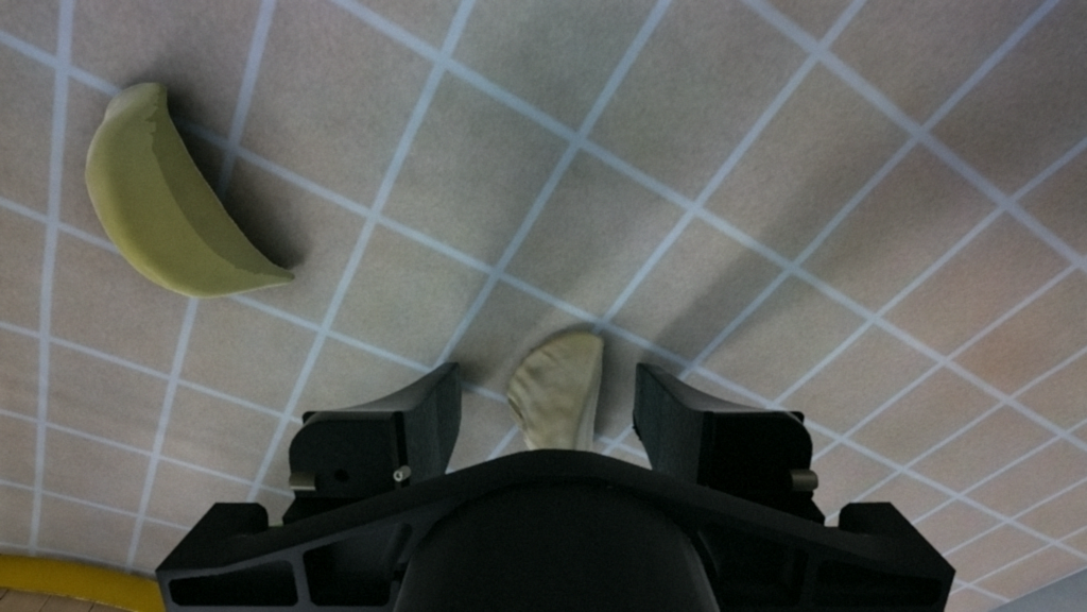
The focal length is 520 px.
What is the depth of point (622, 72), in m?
0.127
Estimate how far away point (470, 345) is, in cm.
17.6
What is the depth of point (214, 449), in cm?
20.3
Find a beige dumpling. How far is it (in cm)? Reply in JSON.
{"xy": [552, 409], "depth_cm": 16.4}
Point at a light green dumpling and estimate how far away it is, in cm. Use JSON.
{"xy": [184, 228], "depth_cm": 12.7}
